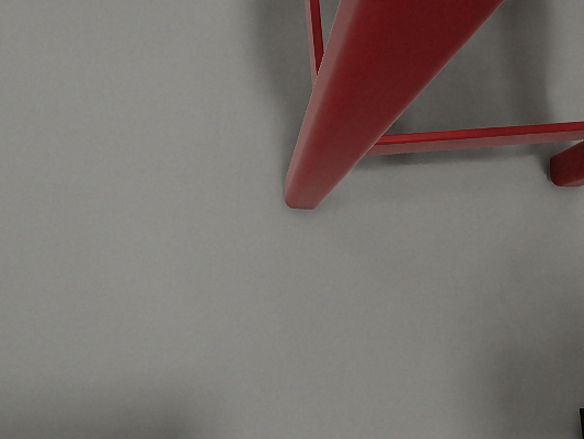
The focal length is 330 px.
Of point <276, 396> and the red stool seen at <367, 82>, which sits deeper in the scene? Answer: Point <276, 396>
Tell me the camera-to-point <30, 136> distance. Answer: 331 millimeters
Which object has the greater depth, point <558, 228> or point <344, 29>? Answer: Point <558, 228>
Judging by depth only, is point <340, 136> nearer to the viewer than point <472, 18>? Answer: No
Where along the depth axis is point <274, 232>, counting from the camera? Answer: 330 millimeters
